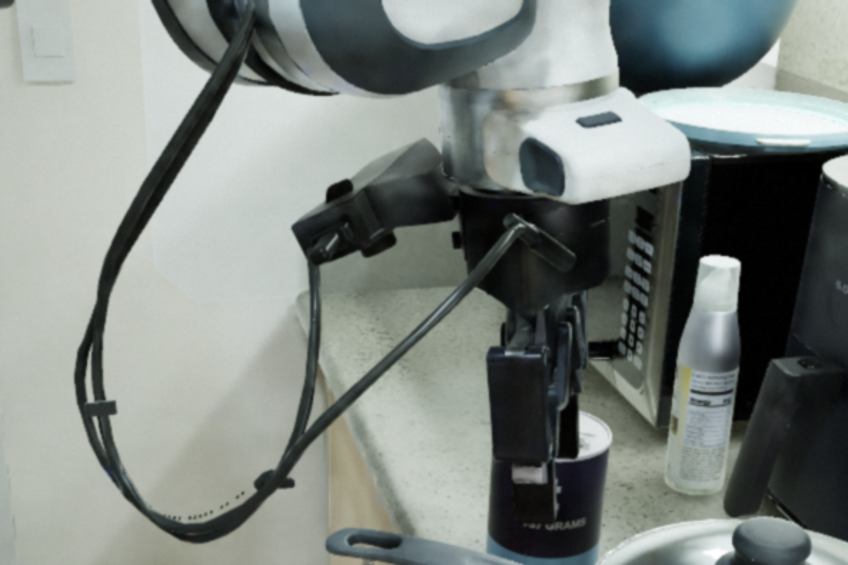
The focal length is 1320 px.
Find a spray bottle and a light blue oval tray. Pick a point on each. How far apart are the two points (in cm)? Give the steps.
Spray bottle: pixel (701, 398), depth: about 112.4 cm
Light blue oval tray: pixel (758, 126), depth: about 124.3 cm
Gap across the image: about 26.8 cm
Depth gap = 124.3 - 112.4 = 11.9 cm
Distance = sqrt(gap across the image^2 + depth gap^2) = sqrt(26.8^2 + 11.9^2) = 29.3 cm
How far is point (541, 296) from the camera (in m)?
0.638
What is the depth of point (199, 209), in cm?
155.7
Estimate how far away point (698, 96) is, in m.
1.327
